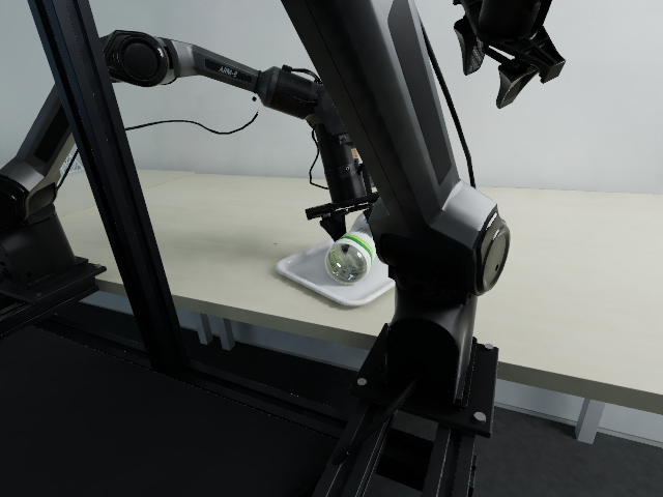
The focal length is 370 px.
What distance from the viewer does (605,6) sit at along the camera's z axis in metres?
0.765

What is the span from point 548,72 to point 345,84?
0.303 metres

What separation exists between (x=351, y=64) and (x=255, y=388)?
0.347 m

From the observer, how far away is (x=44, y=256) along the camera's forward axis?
561 millimetres

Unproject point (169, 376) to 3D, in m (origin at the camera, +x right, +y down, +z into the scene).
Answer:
(-0.186, 0.147, 0.425)

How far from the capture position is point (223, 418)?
363mm

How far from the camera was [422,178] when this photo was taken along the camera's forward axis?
0.225 metres

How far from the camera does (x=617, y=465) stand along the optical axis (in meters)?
1.042

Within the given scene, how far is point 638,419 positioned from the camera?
43.33 inches

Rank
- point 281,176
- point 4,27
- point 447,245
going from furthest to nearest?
point 4,27, point 281,176, point 447,245

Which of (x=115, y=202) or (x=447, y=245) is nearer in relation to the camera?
(x=447, y=245)

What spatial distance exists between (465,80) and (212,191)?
760 mm

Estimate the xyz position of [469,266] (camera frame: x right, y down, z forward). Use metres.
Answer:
(0.098, 0.013, 0.264)

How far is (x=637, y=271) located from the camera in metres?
0.554

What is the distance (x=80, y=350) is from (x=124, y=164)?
280 millimetres

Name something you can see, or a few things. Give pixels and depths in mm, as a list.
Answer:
- clear bottle [348,263]: 550 mm

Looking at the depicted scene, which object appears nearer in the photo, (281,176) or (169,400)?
(169,400)

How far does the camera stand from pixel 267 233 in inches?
30.78
